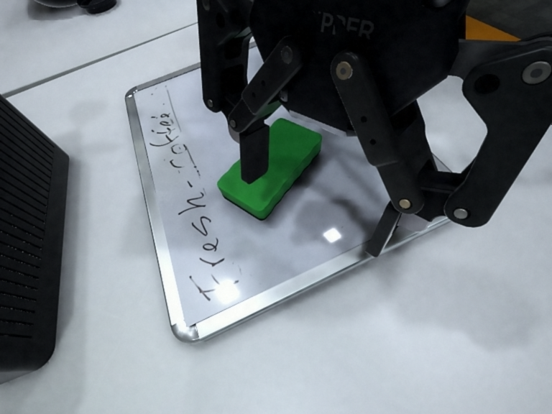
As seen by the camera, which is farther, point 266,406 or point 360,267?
point 360,267

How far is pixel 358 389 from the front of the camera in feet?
0.606

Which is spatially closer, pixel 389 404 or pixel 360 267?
pixel 389 404

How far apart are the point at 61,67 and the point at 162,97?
257mm

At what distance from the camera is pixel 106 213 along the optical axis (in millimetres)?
290

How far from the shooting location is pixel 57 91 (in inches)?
16.72

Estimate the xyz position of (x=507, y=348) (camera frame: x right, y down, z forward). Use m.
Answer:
(0.163, 0.100, 0.186)

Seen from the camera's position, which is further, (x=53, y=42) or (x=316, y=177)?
(x=53, y=42)

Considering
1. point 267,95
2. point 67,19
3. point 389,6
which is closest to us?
point 389,6

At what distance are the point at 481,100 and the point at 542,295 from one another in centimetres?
21.1

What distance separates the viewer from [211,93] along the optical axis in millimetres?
148

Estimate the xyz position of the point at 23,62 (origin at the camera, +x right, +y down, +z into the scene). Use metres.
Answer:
(-0.465, -0.265, 0.485)

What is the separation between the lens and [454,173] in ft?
0.358

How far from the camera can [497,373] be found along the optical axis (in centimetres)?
18.0

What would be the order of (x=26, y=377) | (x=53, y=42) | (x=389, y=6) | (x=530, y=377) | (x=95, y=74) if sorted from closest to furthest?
(x=389, y=6) < (x=530, y=377) < (x=26, y=377) < (x=95, y=74) < (x=53, y=42)

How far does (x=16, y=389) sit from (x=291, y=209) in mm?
269

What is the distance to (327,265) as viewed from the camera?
0.712 feet

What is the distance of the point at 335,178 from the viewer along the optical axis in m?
0.259

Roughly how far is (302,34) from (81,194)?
0.320 metres

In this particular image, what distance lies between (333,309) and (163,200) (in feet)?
0.638

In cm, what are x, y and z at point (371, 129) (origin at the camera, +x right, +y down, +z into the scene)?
(3.5, -2.9, 9.7)

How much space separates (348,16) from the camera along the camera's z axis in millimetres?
88

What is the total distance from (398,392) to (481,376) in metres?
0.057
